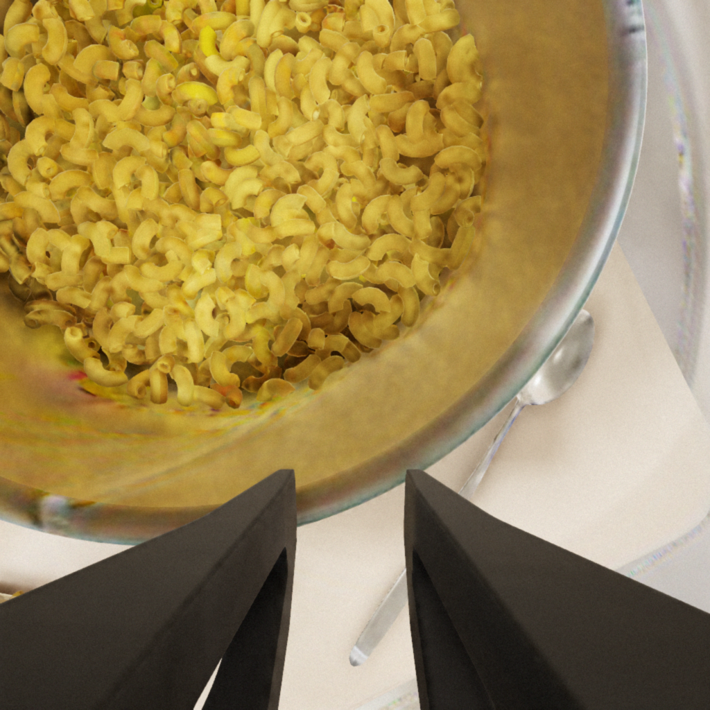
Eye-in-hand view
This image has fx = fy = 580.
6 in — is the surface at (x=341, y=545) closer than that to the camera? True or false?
False

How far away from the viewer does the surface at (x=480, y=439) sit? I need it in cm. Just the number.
24.0

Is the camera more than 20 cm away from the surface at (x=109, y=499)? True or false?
False

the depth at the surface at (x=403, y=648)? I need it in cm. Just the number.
23.7

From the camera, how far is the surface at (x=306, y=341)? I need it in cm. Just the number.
20.9

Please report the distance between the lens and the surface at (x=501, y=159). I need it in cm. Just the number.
18.1

